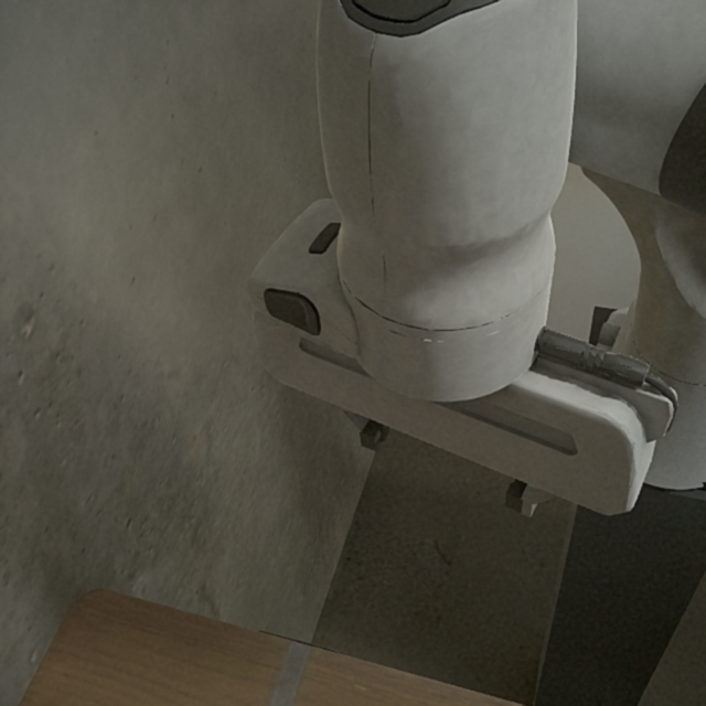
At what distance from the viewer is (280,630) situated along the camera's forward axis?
142.6 cm

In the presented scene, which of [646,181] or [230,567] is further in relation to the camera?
[230,567]

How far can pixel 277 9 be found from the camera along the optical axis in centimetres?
100.4

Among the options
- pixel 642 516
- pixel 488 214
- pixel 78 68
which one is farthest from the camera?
pixel 642 516

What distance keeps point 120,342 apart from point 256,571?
581 millimetres

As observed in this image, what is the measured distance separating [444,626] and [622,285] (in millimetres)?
726

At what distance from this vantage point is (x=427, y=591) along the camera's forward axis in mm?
1670

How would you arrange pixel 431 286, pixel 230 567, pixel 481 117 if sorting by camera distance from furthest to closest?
pixel 230 567 > pixel 431 286 > pixel 481 117

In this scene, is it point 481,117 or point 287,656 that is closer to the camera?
point 481,117

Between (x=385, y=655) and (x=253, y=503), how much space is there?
571 millimetres

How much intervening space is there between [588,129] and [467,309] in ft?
0.264

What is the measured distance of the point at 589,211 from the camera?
1294mm

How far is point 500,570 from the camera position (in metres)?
1.683

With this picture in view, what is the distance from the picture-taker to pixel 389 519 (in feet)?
5.836

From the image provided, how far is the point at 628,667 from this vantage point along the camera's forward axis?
1.140 m

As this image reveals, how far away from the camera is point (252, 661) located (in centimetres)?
73.6

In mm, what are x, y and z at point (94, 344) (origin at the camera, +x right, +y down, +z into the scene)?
(-229, -7, 752)

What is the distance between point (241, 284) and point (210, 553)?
34.5 cm

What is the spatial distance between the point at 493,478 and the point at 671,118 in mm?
1577

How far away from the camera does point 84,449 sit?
76.4cm

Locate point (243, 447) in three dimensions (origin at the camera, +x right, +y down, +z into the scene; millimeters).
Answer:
(-146, 125, 1129)

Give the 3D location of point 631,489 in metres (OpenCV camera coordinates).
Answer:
(0.122, 0.059, 0.370)

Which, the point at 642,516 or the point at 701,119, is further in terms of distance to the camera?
the point at 642,516
